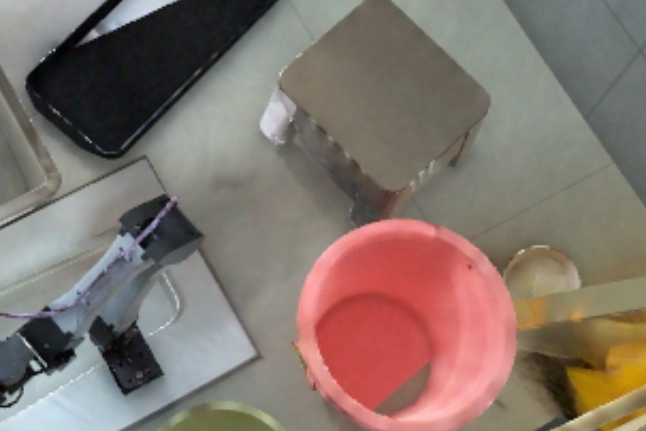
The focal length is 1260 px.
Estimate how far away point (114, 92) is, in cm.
239.6
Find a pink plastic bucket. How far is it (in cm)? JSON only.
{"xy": [365, 284], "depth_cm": 224.9}
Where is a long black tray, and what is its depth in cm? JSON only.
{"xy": [150, 58], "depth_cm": 242.2}
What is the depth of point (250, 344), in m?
2.266
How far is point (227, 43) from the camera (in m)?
2.420
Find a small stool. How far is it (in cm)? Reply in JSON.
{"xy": [382, 82], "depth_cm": 220.3}
